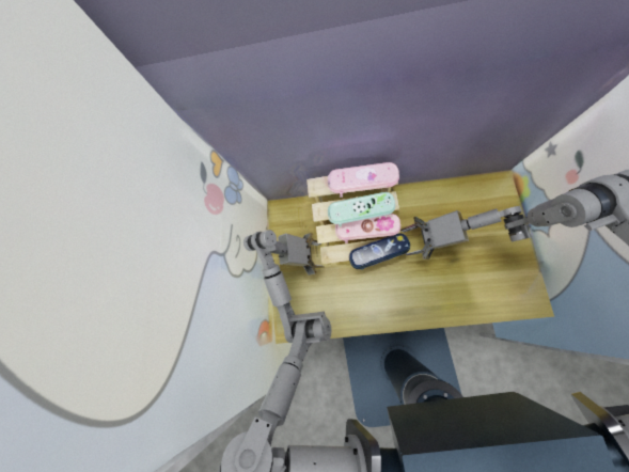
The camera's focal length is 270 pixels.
Please report the distance between the lens and the point at column 507, row 383.
1. 67 cm
2. 322 cm
3. 147 cm
4. 705 cm
=> 3. 147 cm
Find the distance between the mint green pencil case located at column 379, row 201 and the camera.
1. 87 cm
2. 335 cm
3. 170 cm
=> 1. 87 cm
At what distance from the camera does the pink pencil case located at column 356, row 182 appear?
1. 83 cm
2. 137 cm
=> 1. 83 cm
At what distance from the camera does the dark blue pencil case located at column 401, row 240 appear?
1. 94 cm
2. 145 cm
=> 1. 94 cm
From where this photo was taken, how far away is the wooden tiered rack located at column 317, row 188?
1. 19 cm
2. 89 cm
3. 41 cm
=> 2. 89 cm
I'm trying to figure out if the point at column 372, row 447 or the point at column 343, row 411 is closer to the camera. Which?
1. the point at column 372, row 447
2. the point at column 343, row 411
=> 1. the point at column 372, row 447
Does the point at column 452, row 232 lie beyond 190 cm of the camera?
1. No
2. Yes
=> 1. No
Is it more than 20 cm from the camera to the point at column 84, row 459?
1. Yes
2. No
=> 1. Yes
